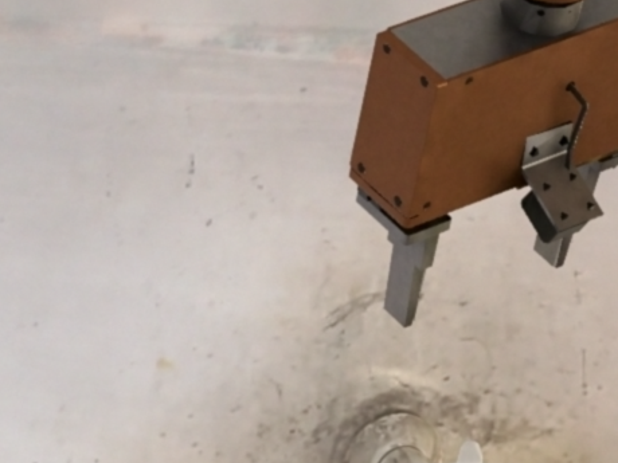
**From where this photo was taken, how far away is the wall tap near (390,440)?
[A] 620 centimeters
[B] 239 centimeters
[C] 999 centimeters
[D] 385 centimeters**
B

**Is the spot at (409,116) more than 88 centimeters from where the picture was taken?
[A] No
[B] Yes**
B

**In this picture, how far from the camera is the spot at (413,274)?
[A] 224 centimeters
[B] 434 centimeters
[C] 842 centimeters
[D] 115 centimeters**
A

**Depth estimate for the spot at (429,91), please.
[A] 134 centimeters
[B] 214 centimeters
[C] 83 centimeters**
B

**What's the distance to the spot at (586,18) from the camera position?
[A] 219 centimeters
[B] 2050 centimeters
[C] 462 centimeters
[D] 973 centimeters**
A

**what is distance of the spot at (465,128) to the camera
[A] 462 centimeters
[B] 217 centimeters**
B

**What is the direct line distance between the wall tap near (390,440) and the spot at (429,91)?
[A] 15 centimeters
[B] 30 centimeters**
B

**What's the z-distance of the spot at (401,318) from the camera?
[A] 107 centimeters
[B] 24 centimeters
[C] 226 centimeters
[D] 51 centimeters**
C

